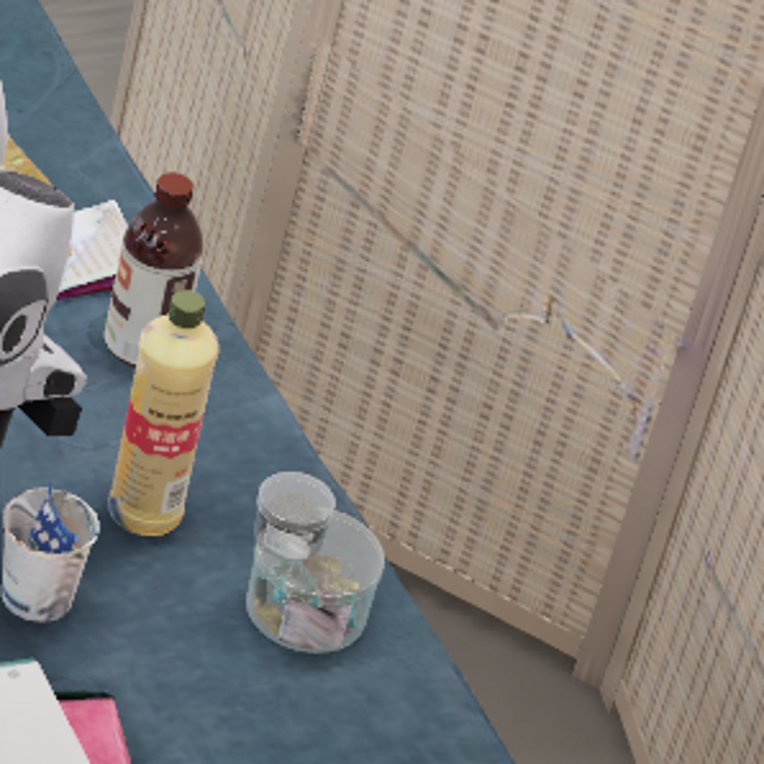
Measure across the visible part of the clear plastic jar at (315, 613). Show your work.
Actual span: about 9.8 cm
Edges: (246, 594), (363, 626)
Span in the image = sqrt((363 - 246)^2 + (626 - 594)^2) = 121 px
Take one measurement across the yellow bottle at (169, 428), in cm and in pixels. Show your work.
Actual span: about 6.1 cm
Edges: (125, 419), (199, 435)
Span in the image = sqrt((199 - 125)^2 + (435 - 419)^2) = 76 px
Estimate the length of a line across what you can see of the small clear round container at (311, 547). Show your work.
Actual span: about 5.4 cm
Edges: (254, 529), (320, 546)
Span in the image = sqrt((320 - 254)^2 + (546 - 529)^2) = 68 px
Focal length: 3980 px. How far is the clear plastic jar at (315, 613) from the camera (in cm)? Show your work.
Depth = focal length * actual span / span in the image = 3980 * 9.8 / 121 = 322.3 cm
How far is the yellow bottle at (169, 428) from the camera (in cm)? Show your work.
Depth = focal length * actual span / span in the image = 3980 * 6.1 / 76 = 319.4 cm
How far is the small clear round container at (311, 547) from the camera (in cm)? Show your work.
Depth = focal length * actual span / span in the image = 3980 * 5.4 / 68 = 316.1 cm
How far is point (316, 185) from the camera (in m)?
4.123
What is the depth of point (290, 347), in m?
4.264
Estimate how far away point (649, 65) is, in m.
3.821
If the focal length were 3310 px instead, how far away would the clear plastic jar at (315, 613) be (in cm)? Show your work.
Depth = focal length * actual span / span in the image = 3310 * 9.8 / 121 = 268.1 cm
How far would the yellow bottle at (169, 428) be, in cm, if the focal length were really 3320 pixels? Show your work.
Depth = focal length * actual span / span in the image = 3320 * 6.1 / 76 = 266.5 cm
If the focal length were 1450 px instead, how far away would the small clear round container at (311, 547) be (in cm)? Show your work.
Depth = focal length * actual span / span in the image = 1450 * 5.4 / 68 = 115.1 cm
